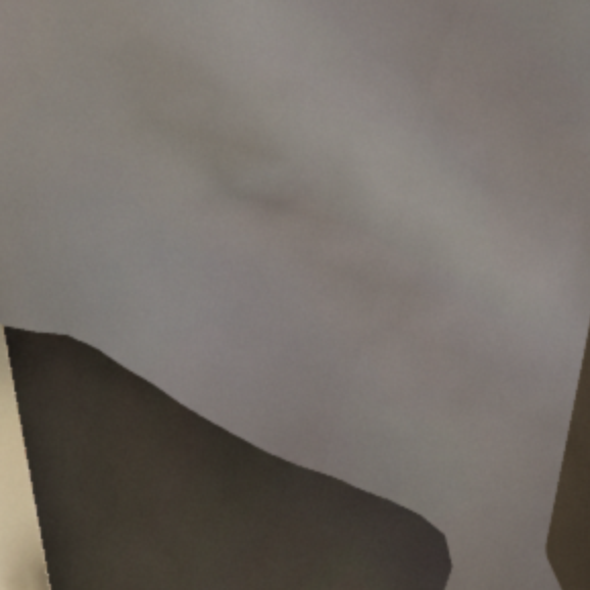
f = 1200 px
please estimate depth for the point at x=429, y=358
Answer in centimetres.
Maybe 14.0 centimetres.
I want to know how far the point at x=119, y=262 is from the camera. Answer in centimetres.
I'd say 13.8 centimetres.
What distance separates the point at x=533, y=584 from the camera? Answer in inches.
Roughly 5.8 inches.
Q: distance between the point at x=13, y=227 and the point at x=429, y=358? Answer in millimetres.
My estimate is 50 millimetres.
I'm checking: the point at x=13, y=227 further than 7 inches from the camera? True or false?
false
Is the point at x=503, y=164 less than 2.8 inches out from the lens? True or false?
false
